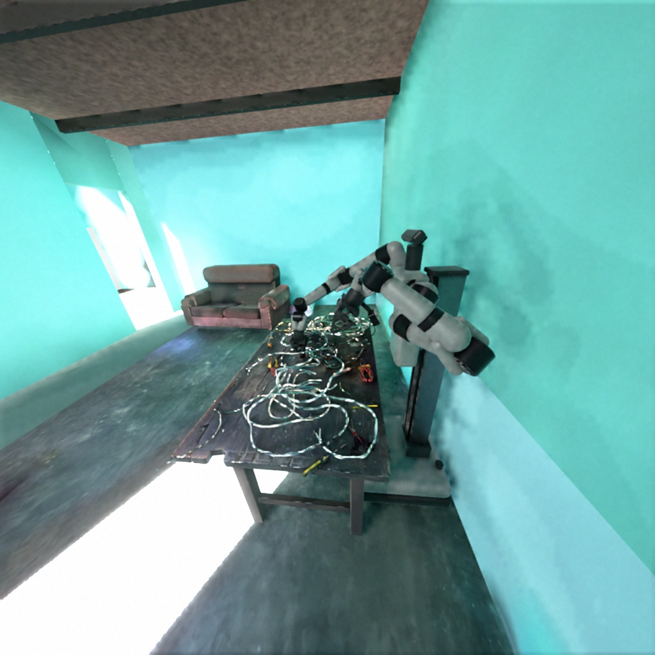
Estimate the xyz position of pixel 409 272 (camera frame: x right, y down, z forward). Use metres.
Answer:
(0.298, -0.200, 0.768)

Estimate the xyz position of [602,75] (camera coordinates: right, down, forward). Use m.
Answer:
(0.607, -0.555, 0.463)

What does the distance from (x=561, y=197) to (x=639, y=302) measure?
0.326 metres

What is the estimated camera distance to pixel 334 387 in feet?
3.021

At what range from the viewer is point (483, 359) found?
45.6 cm

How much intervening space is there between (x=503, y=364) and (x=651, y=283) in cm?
43.6

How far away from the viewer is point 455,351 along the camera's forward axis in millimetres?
461

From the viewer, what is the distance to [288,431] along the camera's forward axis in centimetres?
73.8

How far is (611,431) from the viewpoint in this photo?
456 millimetres

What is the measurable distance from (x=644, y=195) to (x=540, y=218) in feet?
0.741

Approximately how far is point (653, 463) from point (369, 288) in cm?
62.8

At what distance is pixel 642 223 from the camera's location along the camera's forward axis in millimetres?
404

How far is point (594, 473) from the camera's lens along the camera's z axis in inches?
19.22

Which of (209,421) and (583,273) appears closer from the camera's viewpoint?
(583,273)

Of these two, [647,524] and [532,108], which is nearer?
[647,524]

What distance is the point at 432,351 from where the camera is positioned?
0.580 m

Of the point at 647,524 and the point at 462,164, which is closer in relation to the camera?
the point at 647,524
